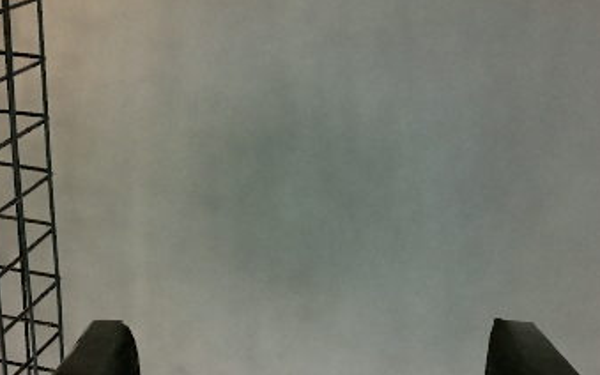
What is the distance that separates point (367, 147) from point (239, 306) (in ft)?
0.191

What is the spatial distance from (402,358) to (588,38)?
0.096 m

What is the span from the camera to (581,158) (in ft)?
0.784

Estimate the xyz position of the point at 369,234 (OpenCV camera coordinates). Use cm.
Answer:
(1.8, 1.2, 25.7)

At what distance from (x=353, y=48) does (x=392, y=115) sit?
0.062 ft

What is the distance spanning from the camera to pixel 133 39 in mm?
251

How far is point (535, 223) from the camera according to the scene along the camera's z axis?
0.247 m

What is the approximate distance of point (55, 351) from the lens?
0.950 ft

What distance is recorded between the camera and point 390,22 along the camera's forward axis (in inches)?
9.33

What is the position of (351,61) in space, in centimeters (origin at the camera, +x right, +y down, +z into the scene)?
(1.2, -3.0, 24.2)

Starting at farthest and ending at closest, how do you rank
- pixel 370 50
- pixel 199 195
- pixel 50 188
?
pixel 199 195 > pixel 370 50 > pixel 50 188

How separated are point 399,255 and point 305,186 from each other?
0.030 m

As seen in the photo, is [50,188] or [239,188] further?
[239,188]

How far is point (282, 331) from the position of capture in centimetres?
27.2

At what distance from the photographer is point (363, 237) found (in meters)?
0.257

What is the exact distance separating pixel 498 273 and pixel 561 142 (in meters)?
0.037

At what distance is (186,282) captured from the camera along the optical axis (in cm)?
27.3

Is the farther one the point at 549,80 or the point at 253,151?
the point at 253,151

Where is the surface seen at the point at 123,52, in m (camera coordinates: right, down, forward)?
(-0.045, -0.034, 0.253)

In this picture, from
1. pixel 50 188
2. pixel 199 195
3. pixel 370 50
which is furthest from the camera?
pixel 199 195

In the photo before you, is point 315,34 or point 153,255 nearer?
point 315,34

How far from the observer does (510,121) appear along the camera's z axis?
23.9 centimetres
